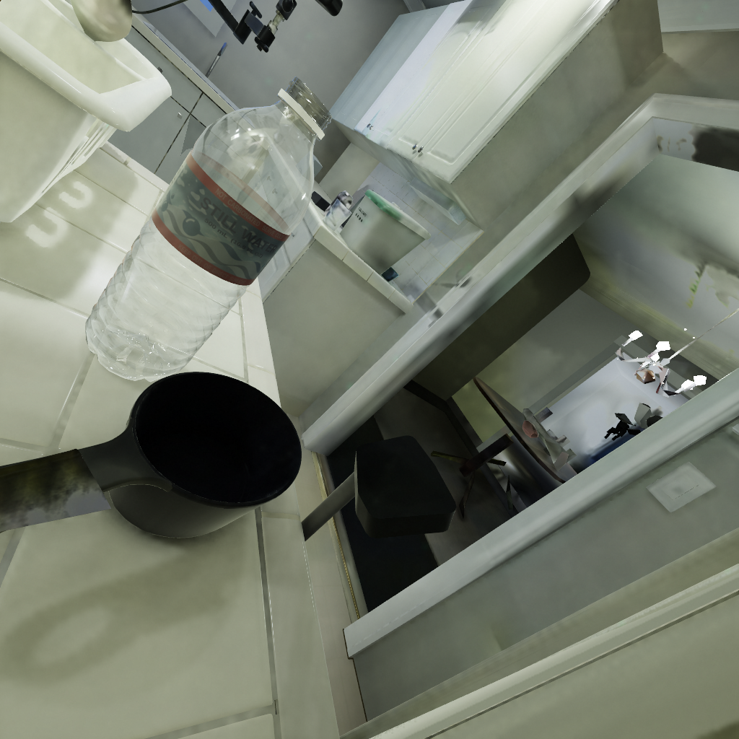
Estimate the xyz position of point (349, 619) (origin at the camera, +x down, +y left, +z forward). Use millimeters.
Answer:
(956, 76, 1335)

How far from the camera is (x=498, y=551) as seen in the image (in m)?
1.039

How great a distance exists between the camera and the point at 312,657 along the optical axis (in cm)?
18.1

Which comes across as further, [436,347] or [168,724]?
[436,347]

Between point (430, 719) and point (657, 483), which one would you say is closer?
point (430, 719)

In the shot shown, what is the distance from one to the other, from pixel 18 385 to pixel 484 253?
1.641 metres

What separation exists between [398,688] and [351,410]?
1070 mm

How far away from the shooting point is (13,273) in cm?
21.5

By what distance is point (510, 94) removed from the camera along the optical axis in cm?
137.7

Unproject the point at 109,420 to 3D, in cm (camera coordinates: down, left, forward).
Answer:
(2.8, 14.4, 19.3)

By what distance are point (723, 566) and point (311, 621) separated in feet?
0.624

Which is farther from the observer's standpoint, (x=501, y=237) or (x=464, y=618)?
(x=501, y=237)

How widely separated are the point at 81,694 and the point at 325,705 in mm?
106

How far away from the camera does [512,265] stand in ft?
4.918

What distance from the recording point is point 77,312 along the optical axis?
230mm

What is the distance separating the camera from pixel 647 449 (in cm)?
89.5

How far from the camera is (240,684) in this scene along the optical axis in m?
0.152
